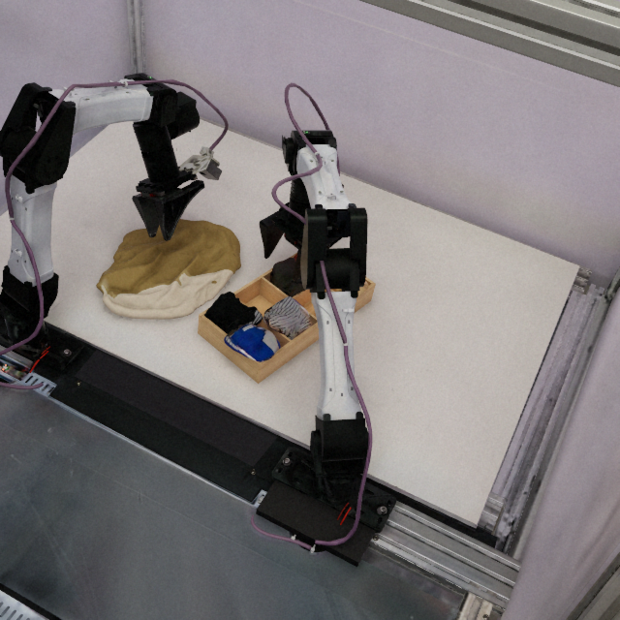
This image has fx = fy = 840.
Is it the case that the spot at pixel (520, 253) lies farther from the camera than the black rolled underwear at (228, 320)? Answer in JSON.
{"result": true}
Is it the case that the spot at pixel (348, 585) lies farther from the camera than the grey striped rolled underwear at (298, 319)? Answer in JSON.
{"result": false}
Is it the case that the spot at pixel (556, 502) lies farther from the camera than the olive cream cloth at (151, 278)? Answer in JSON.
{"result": false}
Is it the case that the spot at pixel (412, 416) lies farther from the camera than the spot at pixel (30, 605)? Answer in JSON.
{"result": true}
